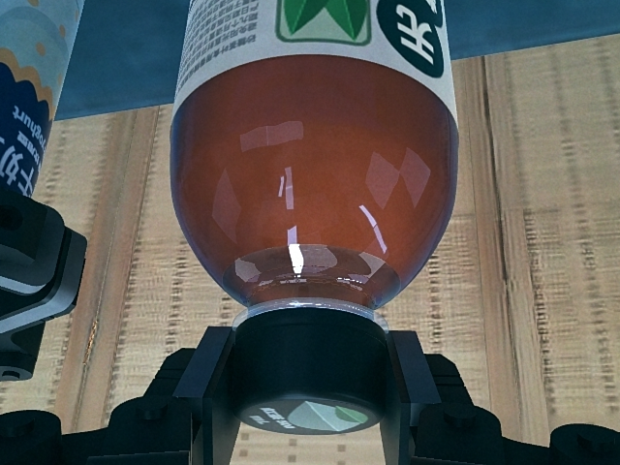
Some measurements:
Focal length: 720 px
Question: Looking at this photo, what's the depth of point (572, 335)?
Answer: approx. 83.8 cm

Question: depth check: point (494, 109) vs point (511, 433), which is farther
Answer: point (494, 109)

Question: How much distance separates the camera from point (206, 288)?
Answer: approx. 92.7 cm

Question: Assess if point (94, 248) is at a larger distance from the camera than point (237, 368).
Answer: yes

